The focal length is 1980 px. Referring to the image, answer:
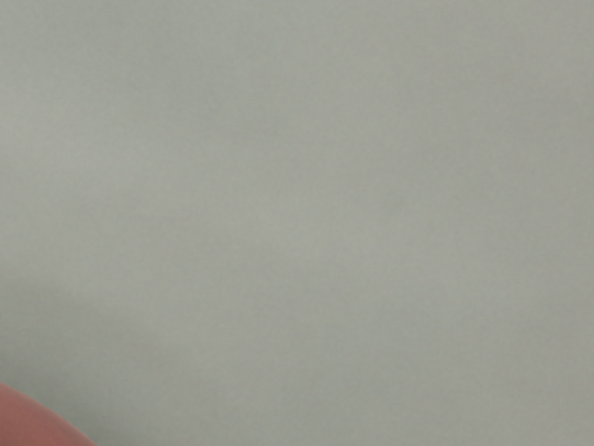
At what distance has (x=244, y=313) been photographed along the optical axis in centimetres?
22.4

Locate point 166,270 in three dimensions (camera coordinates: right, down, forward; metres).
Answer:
(-0.015, 0.005, 0.226)

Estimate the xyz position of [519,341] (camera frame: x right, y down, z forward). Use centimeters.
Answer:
(2.5, 1.3, 22.6)

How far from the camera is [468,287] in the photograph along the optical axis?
9.00 inches

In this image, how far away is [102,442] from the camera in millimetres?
215

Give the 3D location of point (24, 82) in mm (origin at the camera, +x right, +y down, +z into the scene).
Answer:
(-33, -17, 236)

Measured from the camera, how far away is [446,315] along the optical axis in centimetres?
22.7

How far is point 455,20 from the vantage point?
0.246m

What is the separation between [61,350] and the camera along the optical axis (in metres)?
0.220

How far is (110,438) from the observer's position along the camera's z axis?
21.6cm

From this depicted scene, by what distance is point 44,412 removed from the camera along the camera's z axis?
0.586 feet

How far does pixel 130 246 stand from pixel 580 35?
0.062 m

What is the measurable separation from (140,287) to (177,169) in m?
0.016

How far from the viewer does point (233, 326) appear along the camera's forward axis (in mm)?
224
